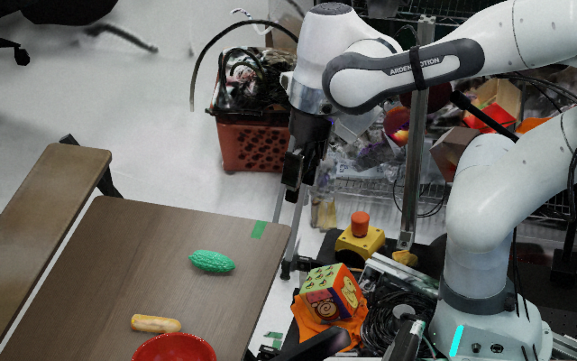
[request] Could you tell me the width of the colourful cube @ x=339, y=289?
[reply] Around 0.11 m across.
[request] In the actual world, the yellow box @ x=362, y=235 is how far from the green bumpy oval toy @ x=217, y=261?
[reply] 0.30 m or so.
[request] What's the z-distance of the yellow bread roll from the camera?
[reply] Maybe 2.42 m.
